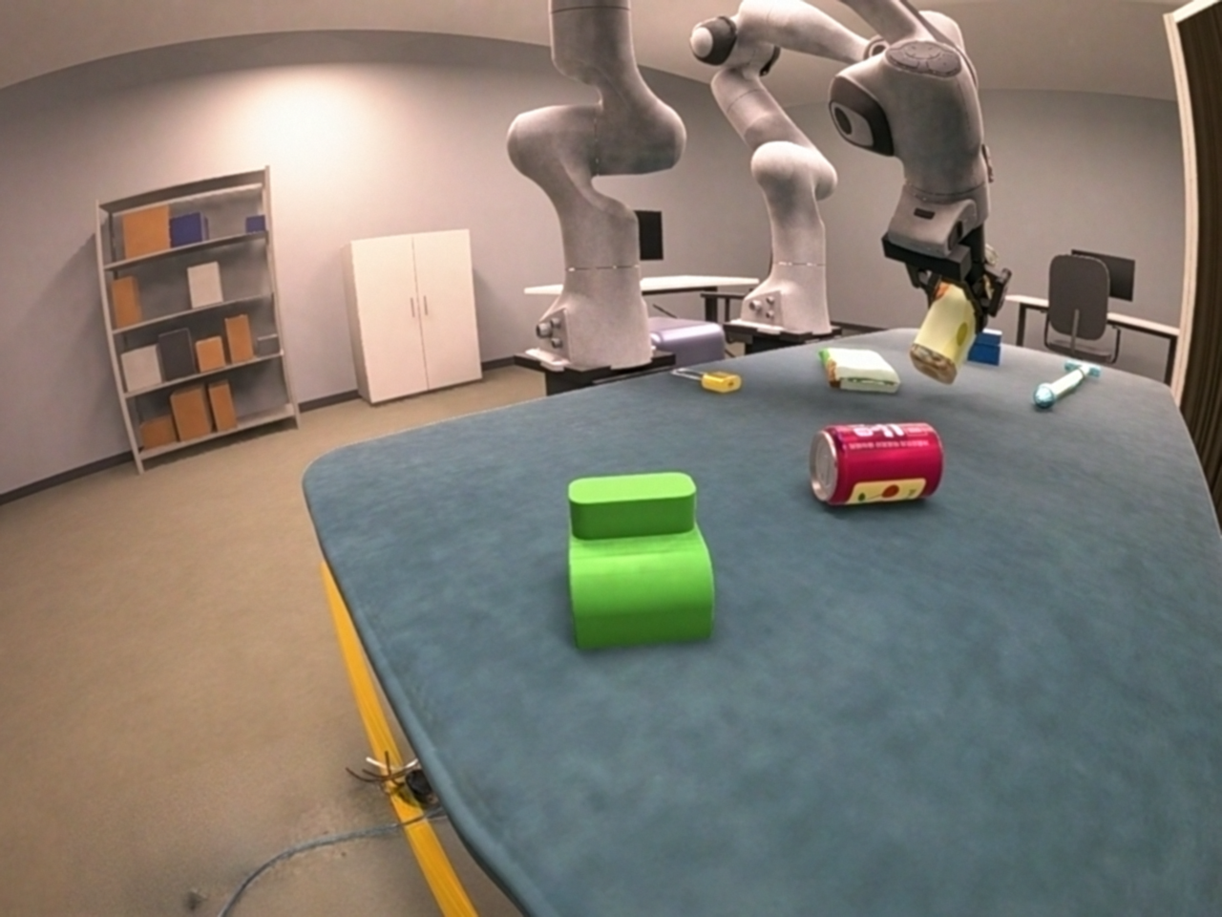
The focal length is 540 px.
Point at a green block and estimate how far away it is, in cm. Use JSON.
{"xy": [627, 553], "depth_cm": 23.9}
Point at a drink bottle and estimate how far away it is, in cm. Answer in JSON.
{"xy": [948, 328], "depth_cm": 53.5}
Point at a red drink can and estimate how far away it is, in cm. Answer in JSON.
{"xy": [902, 467], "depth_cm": 32.2}
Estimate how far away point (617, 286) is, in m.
0.723
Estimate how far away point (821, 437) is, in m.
0.357
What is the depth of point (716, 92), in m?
0.975
